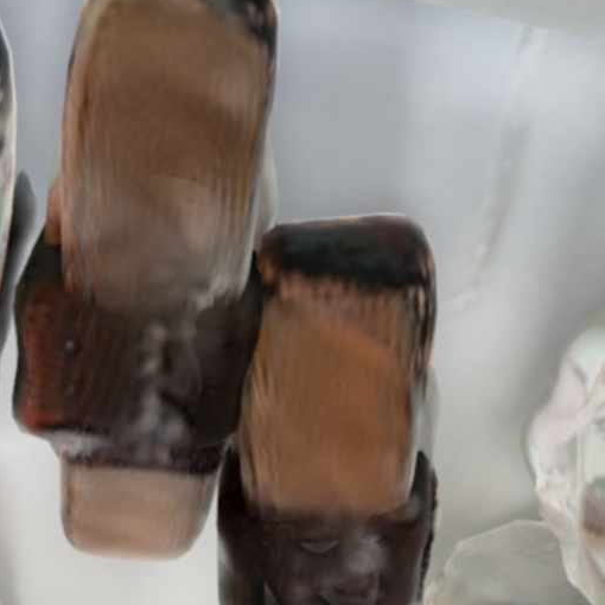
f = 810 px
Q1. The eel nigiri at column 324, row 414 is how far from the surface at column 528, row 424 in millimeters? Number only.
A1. 40

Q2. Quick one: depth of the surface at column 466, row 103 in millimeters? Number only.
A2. 88

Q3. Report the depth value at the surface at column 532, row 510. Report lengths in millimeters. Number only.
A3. 117

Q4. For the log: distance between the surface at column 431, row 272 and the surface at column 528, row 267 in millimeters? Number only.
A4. 27

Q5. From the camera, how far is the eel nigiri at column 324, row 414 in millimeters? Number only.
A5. 76

